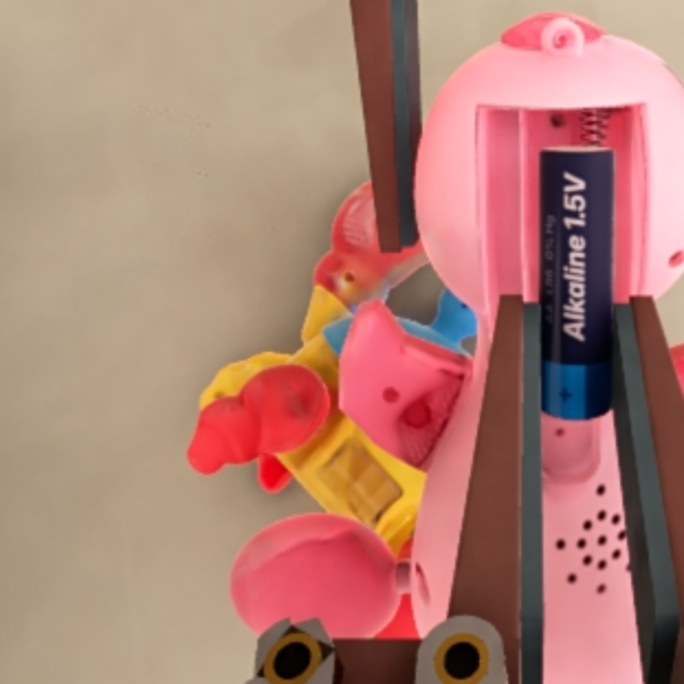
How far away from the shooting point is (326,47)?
359 millimetres

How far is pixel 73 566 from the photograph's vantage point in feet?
1.299

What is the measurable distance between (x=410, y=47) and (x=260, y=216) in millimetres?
210

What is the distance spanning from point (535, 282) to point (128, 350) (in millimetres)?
238

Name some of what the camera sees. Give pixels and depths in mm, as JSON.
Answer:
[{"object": "blue battery", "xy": [572, 265], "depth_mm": 138}]

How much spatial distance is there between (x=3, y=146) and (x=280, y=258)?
0.443ft

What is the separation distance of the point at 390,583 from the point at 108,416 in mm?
207

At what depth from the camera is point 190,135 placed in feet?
1.231

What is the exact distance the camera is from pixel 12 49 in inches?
15.44

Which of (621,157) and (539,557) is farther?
(621,157)

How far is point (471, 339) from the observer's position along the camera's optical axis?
0.352 meters

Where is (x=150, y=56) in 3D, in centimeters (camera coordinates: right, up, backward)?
(-8.5, 13.0, -37.8)

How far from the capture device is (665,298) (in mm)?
331

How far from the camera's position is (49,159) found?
390 millimetres

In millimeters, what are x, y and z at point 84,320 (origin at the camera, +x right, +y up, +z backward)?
(-106, 14, -390)

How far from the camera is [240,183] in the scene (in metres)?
0.371
